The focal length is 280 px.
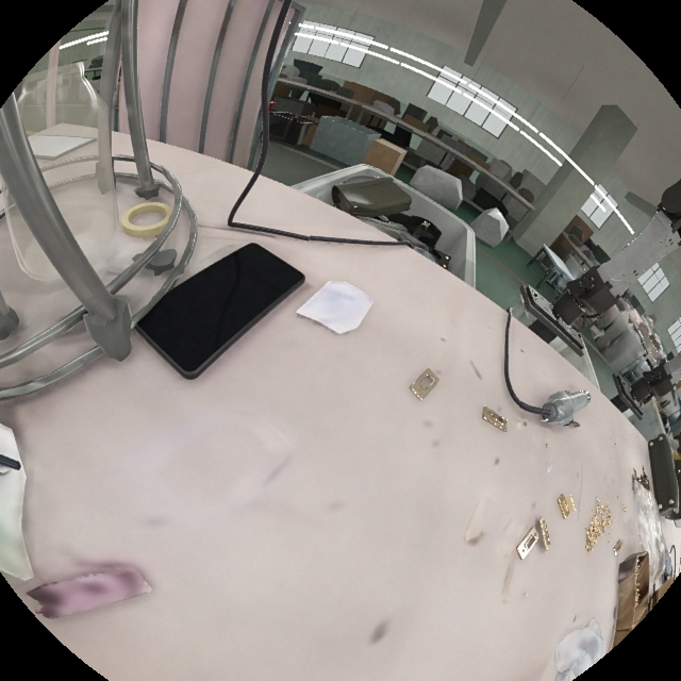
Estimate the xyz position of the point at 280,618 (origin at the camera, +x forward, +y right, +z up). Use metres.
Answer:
(0.108, -0.036, -0.166)

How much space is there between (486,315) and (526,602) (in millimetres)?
387

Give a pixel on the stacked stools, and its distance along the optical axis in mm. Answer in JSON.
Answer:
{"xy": [55, 239], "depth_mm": 82}

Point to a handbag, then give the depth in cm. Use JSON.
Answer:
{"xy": [364, 197], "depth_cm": 87.8}

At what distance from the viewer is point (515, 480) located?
0.230 metres

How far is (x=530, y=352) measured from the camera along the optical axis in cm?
39.1

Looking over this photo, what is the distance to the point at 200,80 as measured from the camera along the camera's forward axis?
0.689m

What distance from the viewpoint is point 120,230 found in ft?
0.767

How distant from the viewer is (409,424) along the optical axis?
229 millimetres

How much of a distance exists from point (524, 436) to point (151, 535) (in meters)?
0.363

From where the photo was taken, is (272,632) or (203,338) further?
(203,338)

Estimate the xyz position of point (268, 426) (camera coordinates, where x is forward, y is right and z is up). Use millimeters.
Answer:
(185, -50, -59)

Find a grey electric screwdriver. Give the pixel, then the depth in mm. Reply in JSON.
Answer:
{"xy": [567, 404], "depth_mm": 288}

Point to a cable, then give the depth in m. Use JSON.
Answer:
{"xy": [269, 60], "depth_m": 0.144}

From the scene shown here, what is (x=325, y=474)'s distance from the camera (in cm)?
17.9

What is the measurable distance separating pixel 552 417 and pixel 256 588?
35.9 centimetres

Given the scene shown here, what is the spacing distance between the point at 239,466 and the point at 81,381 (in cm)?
13.4

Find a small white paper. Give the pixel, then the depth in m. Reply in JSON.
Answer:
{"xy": [331, 309], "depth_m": 0.269}

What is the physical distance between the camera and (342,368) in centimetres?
23.8

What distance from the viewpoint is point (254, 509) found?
0.486 feet

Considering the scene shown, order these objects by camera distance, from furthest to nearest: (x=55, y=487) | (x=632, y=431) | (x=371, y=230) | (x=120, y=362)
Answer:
(x=632, y=431)
(x=371, y=230)
(x=120, y=362)
(x=55, y=487)

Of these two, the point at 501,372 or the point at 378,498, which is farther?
the point at 501,372

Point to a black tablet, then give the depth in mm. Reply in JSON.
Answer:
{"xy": [246, 276], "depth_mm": 248}
